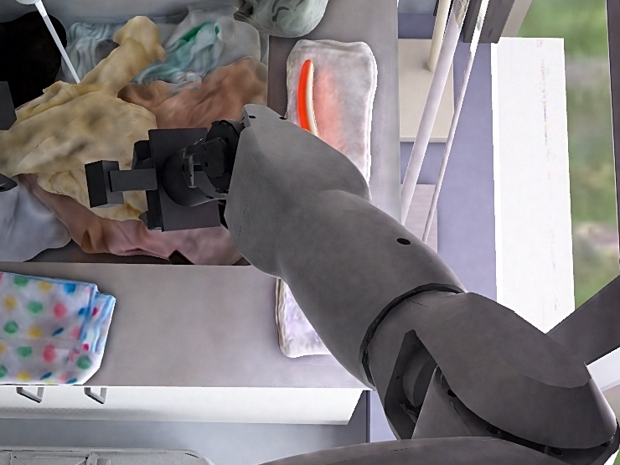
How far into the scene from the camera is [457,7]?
1446mm

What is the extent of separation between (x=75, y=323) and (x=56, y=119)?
232 millimetres

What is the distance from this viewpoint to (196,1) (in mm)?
1300

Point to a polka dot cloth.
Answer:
(1, 342)

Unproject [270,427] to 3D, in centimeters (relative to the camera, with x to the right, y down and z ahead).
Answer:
(-6.9, 33.6, 195.2)

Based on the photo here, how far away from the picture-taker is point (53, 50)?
4.269ft

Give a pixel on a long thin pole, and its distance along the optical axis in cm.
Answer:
(421, 201), 189.9 cm

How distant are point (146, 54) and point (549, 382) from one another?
2.416ft

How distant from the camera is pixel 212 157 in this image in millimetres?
1017

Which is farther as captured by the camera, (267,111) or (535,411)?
(267,111)

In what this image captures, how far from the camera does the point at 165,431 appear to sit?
1.95 m

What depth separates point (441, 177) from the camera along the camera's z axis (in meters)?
1.71

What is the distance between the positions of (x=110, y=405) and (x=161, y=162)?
0.68 meters

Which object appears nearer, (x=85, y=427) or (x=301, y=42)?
(x=301, y=42)

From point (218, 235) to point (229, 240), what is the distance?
0.050ft

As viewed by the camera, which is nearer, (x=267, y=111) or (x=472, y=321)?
(x=472, y=321)

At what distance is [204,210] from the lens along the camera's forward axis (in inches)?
44.96

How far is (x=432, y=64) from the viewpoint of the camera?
6.291 ft

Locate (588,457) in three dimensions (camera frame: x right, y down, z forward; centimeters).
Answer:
(15.9, 12.8, 64.8)
